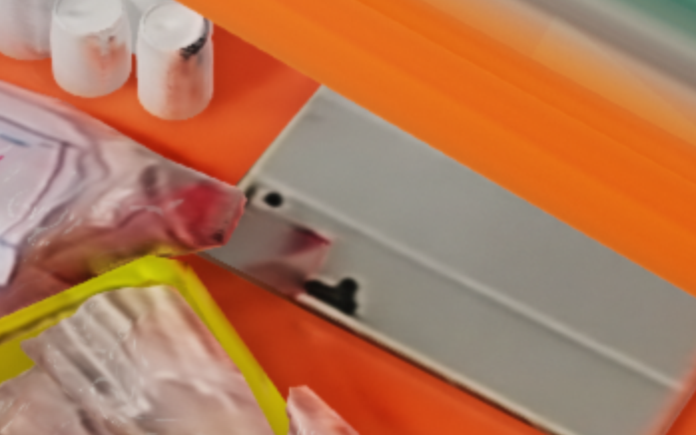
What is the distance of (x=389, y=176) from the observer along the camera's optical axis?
4.897 feet

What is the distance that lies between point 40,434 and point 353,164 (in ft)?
0.843

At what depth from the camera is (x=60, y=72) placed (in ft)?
4.985

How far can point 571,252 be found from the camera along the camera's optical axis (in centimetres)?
146.8

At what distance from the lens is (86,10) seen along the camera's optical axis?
4.924ft

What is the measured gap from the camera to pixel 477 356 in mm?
1427

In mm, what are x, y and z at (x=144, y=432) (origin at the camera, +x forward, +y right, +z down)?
(1321, -96, 101)

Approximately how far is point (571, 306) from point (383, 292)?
96mm

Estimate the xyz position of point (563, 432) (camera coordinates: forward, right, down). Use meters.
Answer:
(1.403, 0.107, 0.107)

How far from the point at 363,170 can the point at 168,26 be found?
12.9 centimetres

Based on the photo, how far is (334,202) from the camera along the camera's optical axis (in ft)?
4.858

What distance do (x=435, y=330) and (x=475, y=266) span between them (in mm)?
46

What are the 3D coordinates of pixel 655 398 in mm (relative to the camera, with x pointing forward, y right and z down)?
(1417, 154, 91)

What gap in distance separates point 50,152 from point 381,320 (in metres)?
0.190

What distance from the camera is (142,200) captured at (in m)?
1.414

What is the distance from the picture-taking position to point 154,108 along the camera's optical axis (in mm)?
1516

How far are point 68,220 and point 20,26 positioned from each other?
15.7cm

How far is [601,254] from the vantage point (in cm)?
146.9
